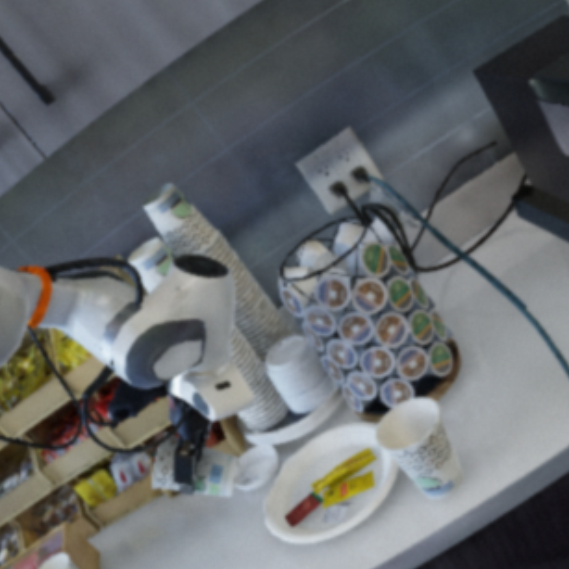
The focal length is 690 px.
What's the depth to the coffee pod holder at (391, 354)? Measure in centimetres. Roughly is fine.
96
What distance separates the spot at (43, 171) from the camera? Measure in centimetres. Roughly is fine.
116
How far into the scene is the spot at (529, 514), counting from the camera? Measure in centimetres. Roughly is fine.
83
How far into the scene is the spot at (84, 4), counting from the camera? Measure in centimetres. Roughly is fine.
77
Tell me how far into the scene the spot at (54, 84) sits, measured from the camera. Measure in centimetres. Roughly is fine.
79
